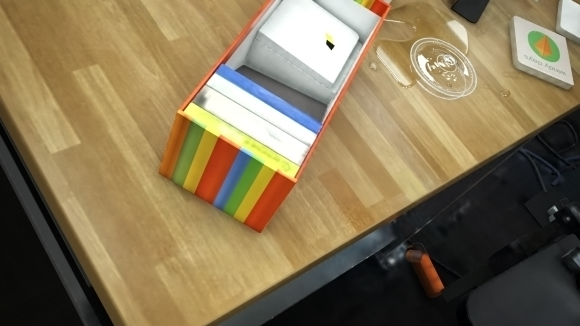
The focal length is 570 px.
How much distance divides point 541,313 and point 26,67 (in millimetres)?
556

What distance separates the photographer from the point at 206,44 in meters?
0.609

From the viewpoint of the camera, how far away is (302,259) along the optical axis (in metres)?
0.510

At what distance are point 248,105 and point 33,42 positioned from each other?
0.231m

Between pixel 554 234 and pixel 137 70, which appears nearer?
pixel 137 70

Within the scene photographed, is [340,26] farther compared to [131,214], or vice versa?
[340,26]

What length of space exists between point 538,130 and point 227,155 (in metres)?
0.481

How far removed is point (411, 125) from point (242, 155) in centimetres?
28.0

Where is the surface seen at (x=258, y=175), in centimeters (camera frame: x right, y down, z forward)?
(-2.5, 1.0, 44.9)

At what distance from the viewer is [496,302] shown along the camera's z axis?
1.857 ft

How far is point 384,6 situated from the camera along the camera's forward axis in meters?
0.600

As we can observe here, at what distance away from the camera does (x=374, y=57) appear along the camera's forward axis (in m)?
0.692

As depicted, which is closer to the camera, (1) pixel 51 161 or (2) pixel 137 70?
(1) pixel 51 161

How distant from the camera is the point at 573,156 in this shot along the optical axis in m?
1.884

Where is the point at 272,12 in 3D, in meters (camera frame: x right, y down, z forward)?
(-0.018, -0.158, 0.594)

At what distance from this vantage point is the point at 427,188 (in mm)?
608

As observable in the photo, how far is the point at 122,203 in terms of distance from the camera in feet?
1.574

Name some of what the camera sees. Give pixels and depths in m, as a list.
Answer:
- white board book (529, 41): 0.809 m
- clear lid (453, 67): 0.701 m
